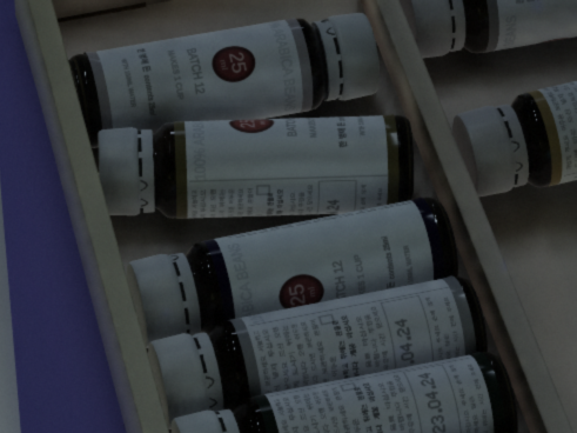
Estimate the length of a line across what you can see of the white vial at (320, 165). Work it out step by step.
Real size: about 6.4 cm
Edge pixels: (154, 171), (413, 162)
Size in pixels = sqrt((413 - 154)^2 + (171 - 162)^2) = 259 px
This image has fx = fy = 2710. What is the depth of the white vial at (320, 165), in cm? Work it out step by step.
Distance from the camera = focal length * real size / size in pixels = 2710 * 6.4 / 259 = 67.0 cm
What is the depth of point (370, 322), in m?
0.64
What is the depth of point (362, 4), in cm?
73.1
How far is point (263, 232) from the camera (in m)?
0.66
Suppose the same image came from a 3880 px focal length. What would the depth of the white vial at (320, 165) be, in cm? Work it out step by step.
Distance from the camera = focal length * real size / size in pixels = 3880 * 6.4 / 259 = 95.9 cm
